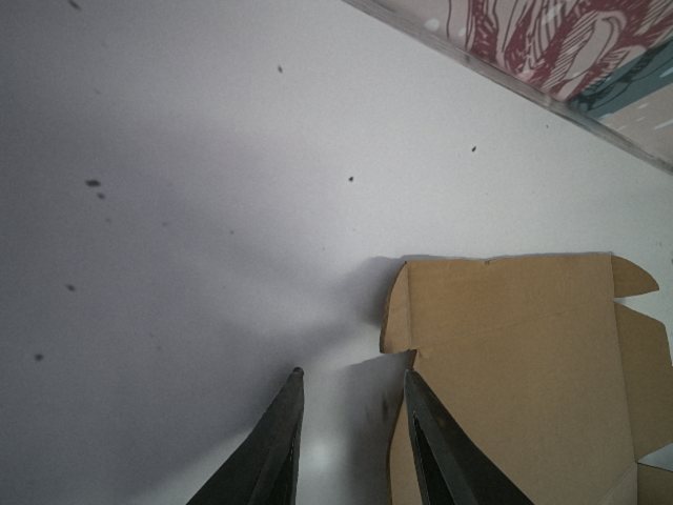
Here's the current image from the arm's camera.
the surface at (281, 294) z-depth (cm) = 9.7
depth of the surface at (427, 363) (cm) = 12.4
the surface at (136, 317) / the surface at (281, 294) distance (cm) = 4.9
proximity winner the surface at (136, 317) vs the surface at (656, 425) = surface at (136, 317)
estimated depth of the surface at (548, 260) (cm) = 18.4
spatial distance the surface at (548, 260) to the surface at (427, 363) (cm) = 14.8
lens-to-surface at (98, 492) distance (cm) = 7.0
